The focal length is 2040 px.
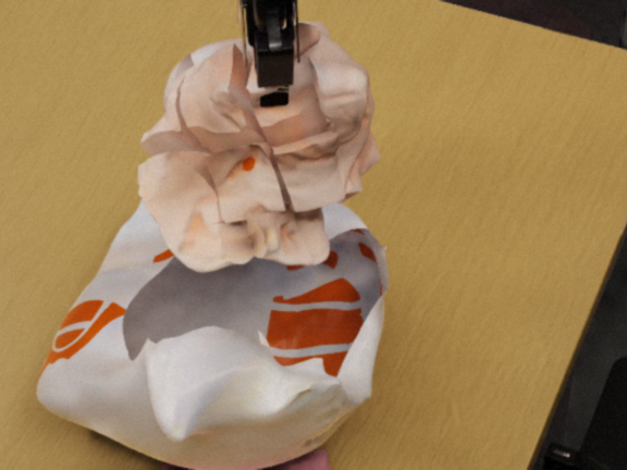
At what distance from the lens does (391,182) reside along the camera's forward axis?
6.687 feet

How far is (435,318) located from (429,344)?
1.27 inches

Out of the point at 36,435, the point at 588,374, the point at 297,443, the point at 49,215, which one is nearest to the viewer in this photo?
the point at 297,443

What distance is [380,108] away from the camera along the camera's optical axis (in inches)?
82.98

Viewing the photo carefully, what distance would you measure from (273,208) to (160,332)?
1.131ft

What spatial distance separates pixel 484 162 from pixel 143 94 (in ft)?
1.193

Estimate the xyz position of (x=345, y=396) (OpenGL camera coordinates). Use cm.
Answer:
(2.6, -13.3, -167.9)

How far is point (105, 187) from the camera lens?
6.681 ft

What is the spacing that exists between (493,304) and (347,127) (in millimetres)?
408

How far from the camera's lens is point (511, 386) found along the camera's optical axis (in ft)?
6.125

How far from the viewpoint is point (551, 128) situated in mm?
2086

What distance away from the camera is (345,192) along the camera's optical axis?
63.20 inches

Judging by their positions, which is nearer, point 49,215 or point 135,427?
point 135,427

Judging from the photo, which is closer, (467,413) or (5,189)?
(467,413)

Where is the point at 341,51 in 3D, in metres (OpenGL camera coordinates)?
(0.022, 0.147, -1.641)

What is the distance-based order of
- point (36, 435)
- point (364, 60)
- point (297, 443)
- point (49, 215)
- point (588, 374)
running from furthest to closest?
point (588, 374)
point (364, 60)
point (49, 215)
point (36, 435)
point (297, 443)

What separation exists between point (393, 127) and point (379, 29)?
14.8 centimetres

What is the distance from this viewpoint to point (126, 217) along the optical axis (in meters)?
2.010

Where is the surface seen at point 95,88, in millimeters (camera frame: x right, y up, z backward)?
(-227, 152, -2130)

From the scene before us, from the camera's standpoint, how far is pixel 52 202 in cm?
202.3

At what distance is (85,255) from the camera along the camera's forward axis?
6.488ft

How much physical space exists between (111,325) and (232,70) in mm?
309

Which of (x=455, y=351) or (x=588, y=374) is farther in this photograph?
(x=588, y=374)
